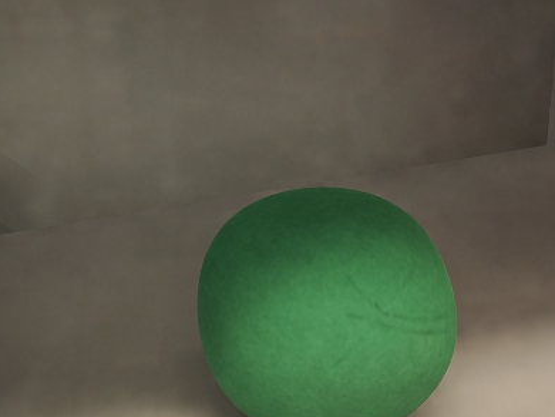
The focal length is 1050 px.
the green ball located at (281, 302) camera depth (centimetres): 22.9
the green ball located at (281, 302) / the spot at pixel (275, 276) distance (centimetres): 0.6
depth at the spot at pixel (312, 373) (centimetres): 23.0
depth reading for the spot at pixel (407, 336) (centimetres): 23.2
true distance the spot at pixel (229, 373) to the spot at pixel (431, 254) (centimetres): 5.5
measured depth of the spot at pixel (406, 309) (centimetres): 23.2
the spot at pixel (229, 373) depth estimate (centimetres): 24.3
